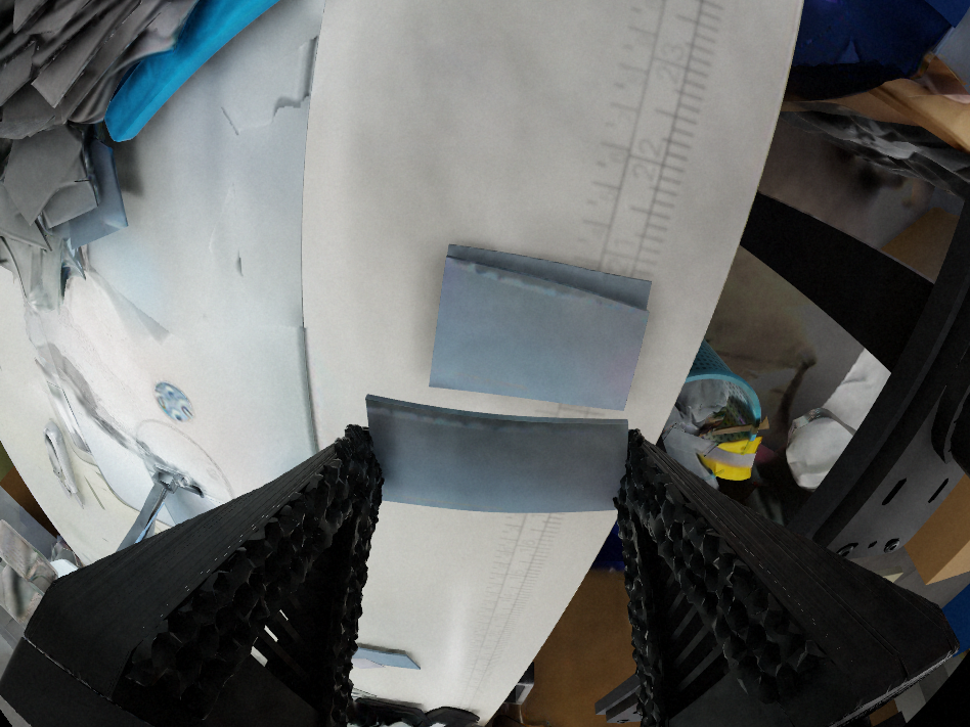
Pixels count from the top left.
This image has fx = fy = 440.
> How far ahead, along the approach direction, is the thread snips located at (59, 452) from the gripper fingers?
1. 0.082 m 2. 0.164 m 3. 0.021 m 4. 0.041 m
4
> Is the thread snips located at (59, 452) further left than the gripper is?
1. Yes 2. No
1
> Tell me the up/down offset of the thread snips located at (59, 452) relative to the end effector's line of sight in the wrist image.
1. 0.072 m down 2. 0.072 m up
1
